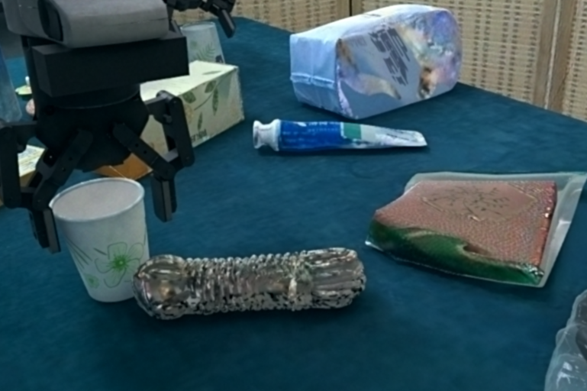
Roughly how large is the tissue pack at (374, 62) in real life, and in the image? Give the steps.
Physical size ~ 23.7 cm
Edges: (293, 86), (460, 37)
Size in pixels = sqrt((460 - 293)**2 + (86 - 37)**2) = 174 px
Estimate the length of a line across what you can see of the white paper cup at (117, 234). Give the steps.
Physical size ~ 6.2 cm
Edges: (71, 255), (145, 222)
Size in pixels = sqrt((145 - 71)**2 + (255 - 222)**2) = 81 px
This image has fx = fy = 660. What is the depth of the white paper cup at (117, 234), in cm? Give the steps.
Distance = focal length * physical size / size in pixels = 660 * 6.2 / 81 = 50.5 cm
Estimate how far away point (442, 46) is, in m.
0.893
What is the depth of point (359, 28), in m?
0.824
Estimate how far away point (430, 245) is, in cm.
54.1
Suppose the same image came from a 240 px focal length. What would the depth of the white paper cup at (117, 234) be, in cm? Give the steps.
Distance = focal length * physical size / size in pixels = 240 * 6.2 / 81 = 18.4 cm
